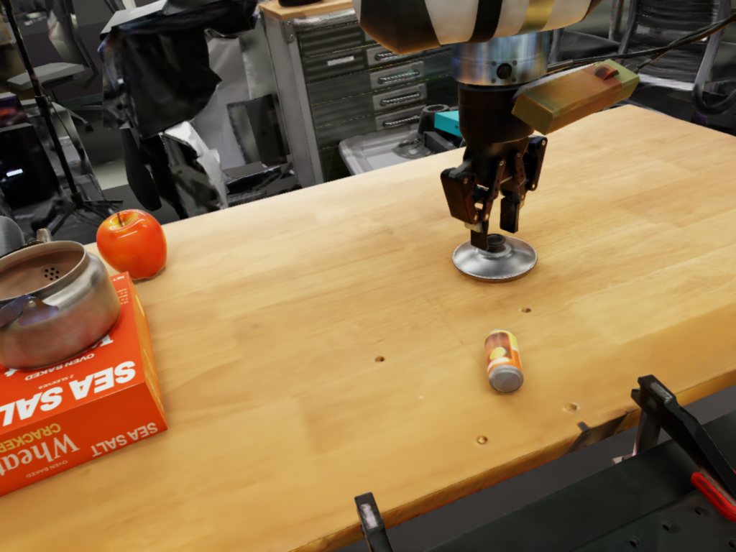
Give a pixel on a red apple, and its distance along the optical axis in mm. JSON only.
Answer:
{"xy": [129, 238], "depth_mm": 646}

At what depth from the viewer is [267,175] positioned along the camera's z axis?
2328mm

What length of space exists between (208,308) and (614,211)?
0.516 m

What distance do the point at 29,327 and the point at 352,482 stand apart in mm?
290

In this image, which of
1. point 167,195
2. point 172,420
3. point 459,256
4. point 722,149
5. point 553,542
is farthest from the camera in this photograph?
point 167,195

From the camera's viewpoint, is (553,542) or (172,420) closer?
(553,542)

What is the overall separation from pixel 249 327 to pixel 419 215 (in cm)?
29.4

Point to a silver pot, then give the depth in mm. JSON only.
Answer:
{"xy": [60, 304], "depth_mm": 451}

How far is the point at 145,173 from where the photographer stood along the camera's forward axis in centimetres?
223.0

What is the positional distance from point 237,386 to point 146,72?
1.651 metres

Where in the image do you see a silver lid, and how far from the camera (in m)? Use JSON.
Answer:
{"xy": [467, 260], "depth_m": 0.617}

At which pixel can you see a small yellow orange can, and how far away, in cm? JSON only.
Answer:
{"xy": [502, 372], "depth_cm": 44.8}

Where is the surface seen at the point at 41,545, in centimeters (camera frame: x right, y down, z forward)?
(-23.7, 19.6, 39.6)

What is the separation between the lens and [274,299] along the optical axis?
625 mm

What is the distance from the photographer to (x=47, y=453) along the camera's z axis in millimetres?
436

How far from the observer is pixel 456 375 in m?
0.487

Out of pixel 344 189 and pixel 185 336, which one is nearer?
pixel 185 336

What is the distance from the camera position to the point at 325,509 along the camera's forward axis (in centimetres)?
39.1

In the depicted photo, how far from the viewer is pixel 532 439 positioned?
419 mm

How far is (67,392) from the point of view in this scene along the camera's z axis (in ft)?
1.455

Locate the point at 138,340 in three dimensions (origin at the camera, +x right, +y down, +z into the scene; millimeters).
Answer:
(-207, 58, 492)
